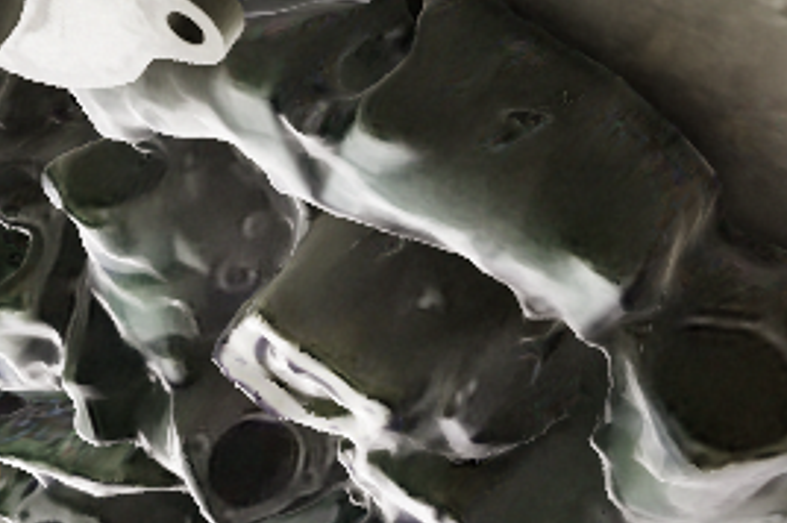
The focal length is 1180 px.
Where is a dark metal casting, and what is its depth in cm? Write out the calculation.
Pixel: (629, 192)
Endpoints: (370, 77), (675, 268)
Size in the image = sqrt((675 - 370)^2 + (268 - 77)^2) = 360 px
Physical size: about 14.0 cm
Distance = focal length * physical size / size in the image = 1180 * 14.0 / 360 = 45.9 cm
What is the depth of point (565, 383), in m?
0.56
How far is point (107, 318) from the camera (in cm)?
64.8
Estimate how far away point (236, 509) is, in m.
0.64
